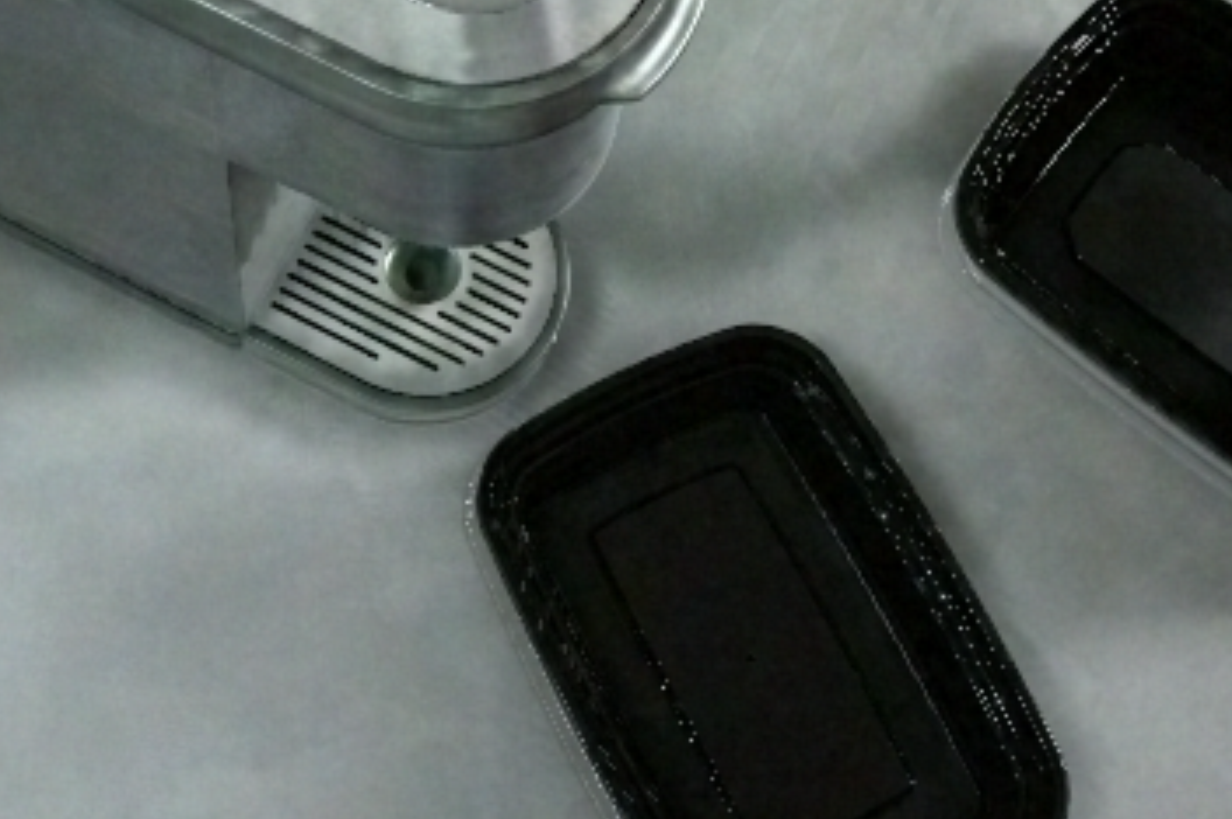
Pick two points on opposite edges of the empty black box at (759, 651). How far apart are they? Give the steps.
Physical span ≈ 15.0 cm
Edge pixels: (581, 741), (955, 554)
Apparent span = √((955 - 581)² + (741 - 554)²) = 418 px
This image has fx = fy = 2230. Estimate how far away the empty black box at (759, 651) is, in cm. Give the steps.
Distance from the camera = focal length · physical span / apparent span = 2230 · 15.0 / 418 = 80.0 cm
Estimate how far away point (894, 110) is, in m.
0.89
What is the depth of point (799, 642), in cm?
80.9
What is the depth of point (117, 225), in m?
0.78
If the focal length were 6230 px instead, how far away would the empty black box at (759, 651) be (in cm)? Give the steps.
Distance from the camera = focal length · physical span / apparent span = 6230 · 15.0 / 418 = 223.6 cm
